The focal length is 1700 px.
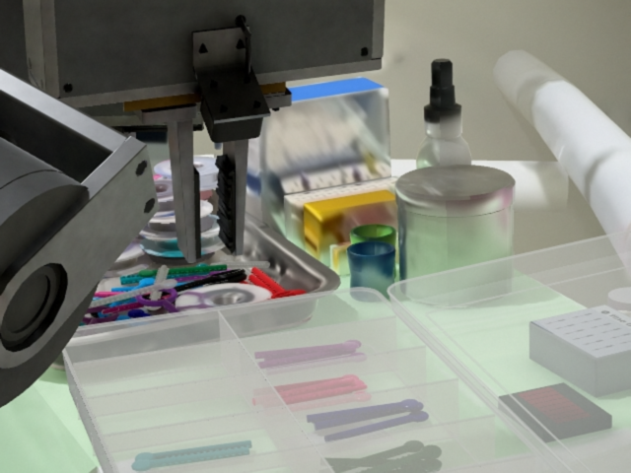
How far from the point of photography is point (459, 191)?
1069 mm

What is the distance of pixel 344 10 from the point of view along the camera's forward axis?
801 millimetres

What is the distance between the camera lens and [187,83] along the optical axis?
0.789m

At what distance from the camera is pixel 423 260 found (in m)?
1.081

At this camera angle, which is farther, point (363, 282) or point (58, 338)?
point (363, 282)

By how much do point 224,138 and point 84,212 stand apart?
0.284 m

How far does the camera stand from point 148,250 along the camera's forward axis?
1.173 meters

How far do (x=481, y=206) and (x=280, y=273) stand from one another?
15.2 cm

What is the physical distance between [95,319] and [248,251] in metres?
0.159

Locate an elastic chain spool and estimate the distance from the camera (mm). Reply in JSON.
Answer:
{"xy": [150, 245], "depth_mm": 1183}

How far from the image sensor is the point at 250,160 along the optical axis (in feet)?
3.927

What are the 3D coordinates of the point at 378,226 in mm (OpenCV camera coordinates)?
(42, -7, 1147)

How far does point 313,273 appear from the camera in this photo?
108.9 centimetres

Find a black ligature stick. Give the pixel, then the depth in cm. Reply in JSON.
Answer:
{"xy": [221, 275], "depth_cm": 112.2}

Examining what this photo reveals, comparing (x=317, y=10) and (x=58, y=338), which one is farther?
(x=317, y=10)

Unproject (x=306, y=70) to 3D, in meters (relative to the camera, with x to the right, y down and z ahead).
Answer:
(-0.004, -0.079, 0.808)

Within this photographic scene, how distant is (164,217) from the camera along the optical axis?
3.829ft

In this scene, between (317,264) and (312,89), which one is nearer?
(317,264)

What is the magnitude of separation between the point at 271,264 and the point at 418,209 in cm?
12.6
